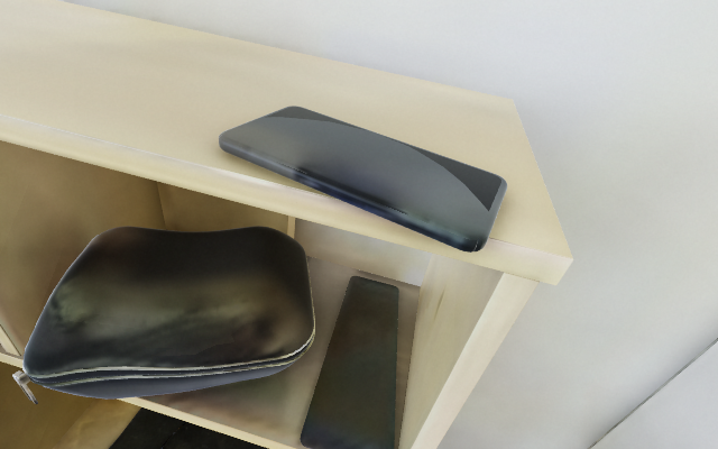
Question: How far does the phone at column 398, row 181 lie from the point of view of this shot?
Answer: about 18.0 centimetres

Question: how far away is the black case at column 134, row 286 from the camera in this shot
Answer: about 31.2 centimetres

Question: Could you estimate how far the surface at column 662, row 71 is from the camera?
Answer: about 35.5 centimetres

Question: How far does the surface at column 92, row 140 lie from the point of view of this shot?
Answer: about 18.7 centimetres

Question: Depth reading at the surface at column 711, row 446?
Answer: about 48.3 centimetres

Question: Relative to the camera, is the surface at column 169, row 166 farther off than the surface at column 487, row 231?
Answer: yes

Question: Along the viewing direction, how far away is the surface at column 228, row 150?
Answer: about 19.0 centimetres

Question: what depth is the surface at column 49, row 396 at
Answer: about 66.9 centimetres

